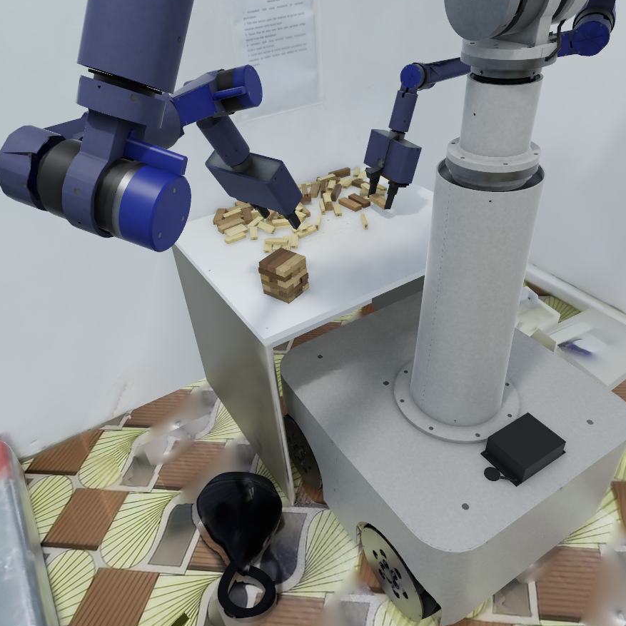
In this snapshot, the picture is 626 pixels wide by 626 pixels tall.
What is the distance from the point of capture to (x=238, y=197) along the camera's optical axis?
36.37 inches

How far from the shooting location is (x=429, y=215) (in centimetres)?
131.1

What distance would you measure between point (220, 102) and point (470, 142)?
35.7 cm

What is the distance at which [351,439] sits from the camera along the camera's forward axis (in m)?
1.042

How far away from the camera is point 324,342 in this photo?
50.05 inches

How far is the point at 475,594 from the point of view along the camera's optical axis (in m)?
0.985

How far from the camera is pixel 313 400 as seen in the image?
3.694ft

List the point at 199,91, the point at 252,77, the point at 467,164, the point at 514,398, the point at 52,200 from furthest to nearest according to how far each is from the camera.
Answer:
the point at 514,398 → the point at 467,164 → the point at 252,77 → the point at 199,91 → the point at 52,200

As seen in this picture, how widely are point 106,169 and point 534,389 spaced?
98.7 cm

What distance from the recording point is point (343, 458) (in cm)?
102.5

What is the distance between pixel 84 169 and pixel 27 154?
54 millimetres

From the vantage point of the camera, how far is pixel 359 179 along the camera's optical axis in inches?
58.73

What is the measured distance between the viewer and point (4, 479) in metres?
1.239

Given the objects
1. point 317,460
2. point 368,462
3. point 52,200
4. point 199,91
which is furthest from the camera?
point 317,460

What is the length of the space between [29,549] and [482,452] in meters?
0.947

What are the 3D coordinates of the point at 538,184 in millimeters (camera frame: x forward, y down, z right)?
(767, -186, 326)

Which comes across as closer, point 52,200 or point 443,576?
point 52,200

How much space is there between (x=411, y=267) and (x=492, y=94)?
47.0cm

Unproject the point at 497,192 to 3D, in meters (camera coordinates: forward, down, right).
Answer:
(0.754, -0.172, 0.262)

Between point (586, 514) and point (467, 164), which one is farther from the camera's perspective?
point (586, 514)

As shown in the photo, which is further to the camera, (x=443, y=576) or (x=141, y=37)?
(x=443, y=576)

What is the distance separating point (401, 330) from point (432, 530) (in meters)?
0.518

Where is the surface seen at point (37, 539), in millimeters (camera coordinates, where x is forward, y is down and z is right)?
(1221, 518, -631)
